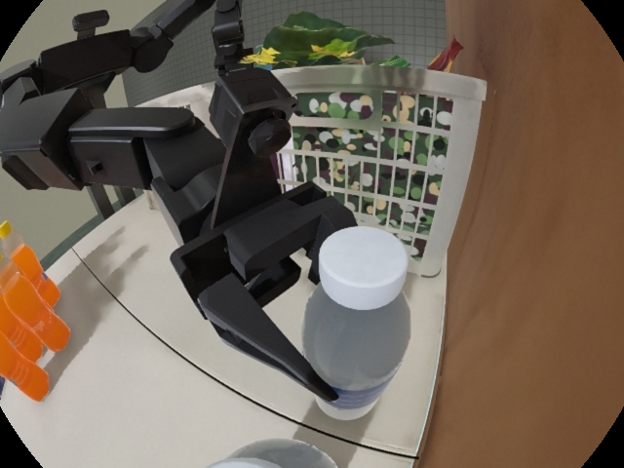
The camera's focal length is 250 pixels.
the wine red snack bag at (448, 59) distance from the green snack bag at (297, 43): 0.170 m
Distance (the white snack crate at (467, 120), the orange bottle at (50, 324)): 0.550 m
more distant of point (228, 318) / the orange bottle at (50, 324): the orange bottle at (50, 324)
measured distance point (228, 318) to point (363, 361): 0.057 m
the green snack bag at (297, 43) to the wine red snack bag at (448, 59) depth separation: 0.070 m
